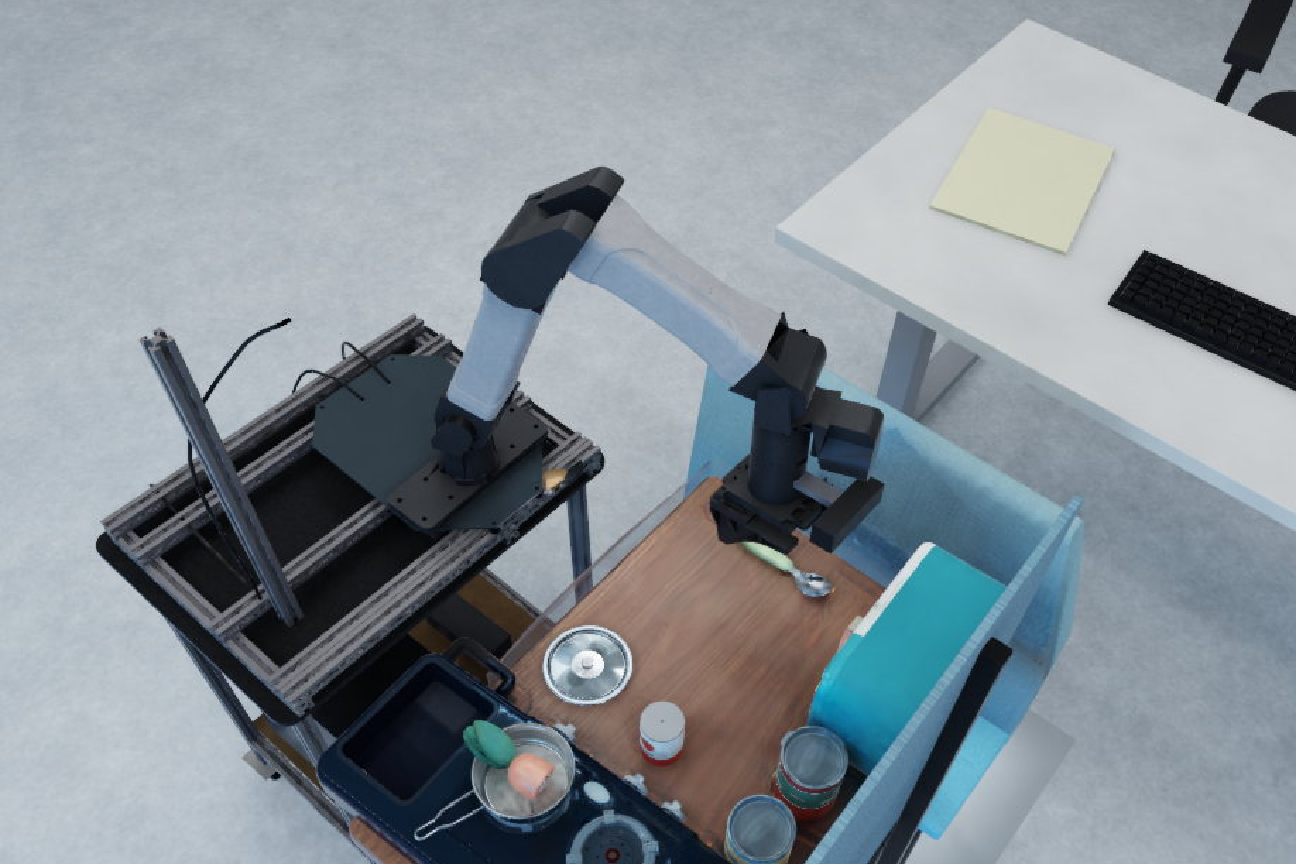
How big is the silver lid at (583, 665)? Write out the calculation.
True size ~ 9.9 cm
Opposite edges: (542, 665), (633, 665)
Size in pixels = 633 - 542 = 91 px
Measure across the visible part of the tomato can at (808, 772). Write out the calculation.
True size ~ 6.4 cm
Opposite edges: (777, 767), (842, 778)
Size in pixels = sqrt((842 - 777)**2 + (778 - 767)**2) = 66 px
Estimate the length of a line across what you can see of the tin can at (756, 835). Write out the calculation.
True size ~ 6.5 cm
Opposite edges: (727, 825), (791, 847)
Size in pixels = sqrt((791 - 727)**2 + (847 - 825)**2) = 68 px
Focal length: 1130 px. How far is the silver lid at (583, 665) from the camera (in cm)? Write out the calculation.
Distance from the camera = focal length * true size / size in pixels = 1130 * 9.9 / 91 = 122.9 cm
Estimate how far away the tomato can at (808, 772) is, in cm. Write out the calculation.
Distance from the camera = focal length * true size / size in pixels = 1130 * 6.4 / 66 = 109.6 cm
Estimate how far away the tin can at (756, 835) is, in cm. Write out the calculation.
Distance from the camera = focal length * true size / size in pixels = 1130 * 6.5 / 68 = 108.0 cm
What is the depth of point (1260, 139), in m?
1.829
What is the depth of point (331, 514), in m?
1.352
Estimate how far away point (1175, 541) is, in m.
2.254
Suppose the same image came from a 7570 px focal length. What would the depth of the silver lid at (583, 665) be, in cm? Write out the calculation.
Distance from the camera = focal length * true size / size in pixels = 7570 * 9.9 / 91 = 823.5 cm
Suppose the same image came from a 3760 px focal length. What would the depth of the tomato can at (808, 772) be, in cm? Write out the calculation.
Distance from the camera = focal length * true size / size in pixels = 3760 * 6.4 / 66 = 364.6 cm
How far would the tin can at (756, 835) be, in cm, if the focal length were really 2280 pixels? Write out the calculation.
Distance from the camera = focal length * true size / size in pixels = 2280 * 6.5 / 68 = 217.9 cm
